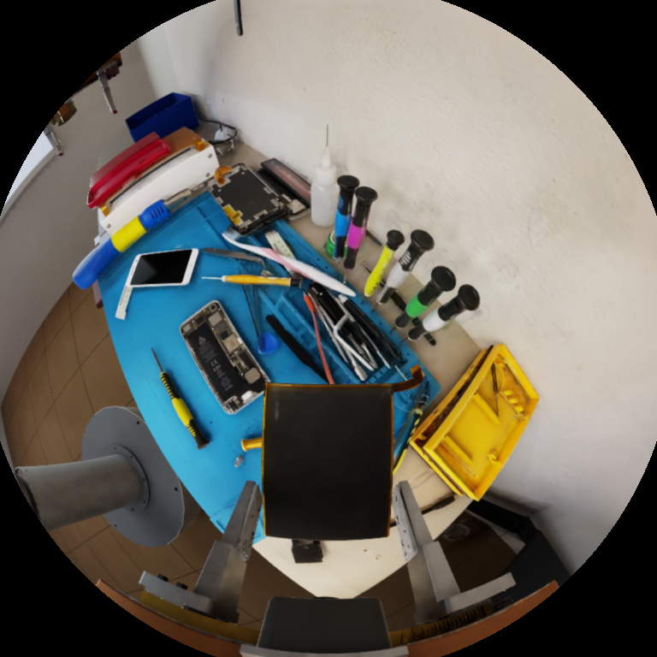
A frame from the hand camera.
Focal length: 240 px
Q1. Give me the range from the camera to the black rectangular panel at <329, 449>. Tell me briefly.
A1. The depth is 108 mm.

Q2. Which one is more distant from the lens: the white squeeze bottle at <325, 207> or the open silver phone at <236, 375>? Tell me briefly.
A2. I'd go with the white squeeze bottle.

Q3. How far does the yellow tool case at <459, 441> lie from the point of view of this shot? Tell me briefly.
A3. The camera is 206 mm from the yellow tool case at <459, 441>.

Q4. Can you see whether pixel <260, 563> or pixel <327, 499> is farther from the camera? Tell me briefly.
A4. Pixel <260, 563> sits farther back.

Q5. As seen in the photo, which lies farther from the camera: pixel <345, 422> or pixel <422, 471>? Tell me briefly.
A5. pixel <422, 471>

Q6. If I'm looking through this camera, how far away is pixel <309, 439>? Tell me briefly.
A6. Roughly 110 mm from the viewpoint.

Q7. Figure out whether pixel <134, 237> or pixel <121, 378> is nearer the camera. Tell me briefly.
A7. Should be pixel <134, 237>.

Q8. Estimate how far the open silver phone at <236, 375> lies from the black rectangular panel at <329, 449> in the physical scene. Tell me briefly.
A8. Straight line: 160 mm.

